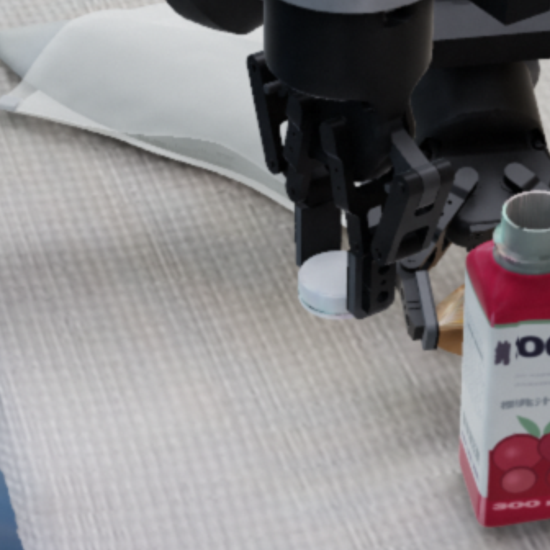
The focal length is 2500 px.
Looking at this photo, what's the depth of the point at (547, 326) in feet? A rough figure will do.
=> 4
In this image, which is closer: the point at (125, 300) or the point at (4, 7)?
=> point at (125, 300)
How far away does the point at (28, 45) sit from the point where this was shot in feet? A rough figure will do.
=> 6
the depth at the point at (359, 414) in feet? A rough figure will do.
=> 5
the point at (414, 166) further than 7 ft from cam
Reply YES or NO.
=> NO
Roughly how far is the point at (125, 300) from the point at (28, 45) in the actual scene in feet? A rough figure will do.
=> 1
Q: distance between the point at (414, 166) and the point at (359, 414) in feet? A rough figure will do.
=> 1
From the camera, how far is the point at (275, 7) in feet? A rough figure will do.
=> 4
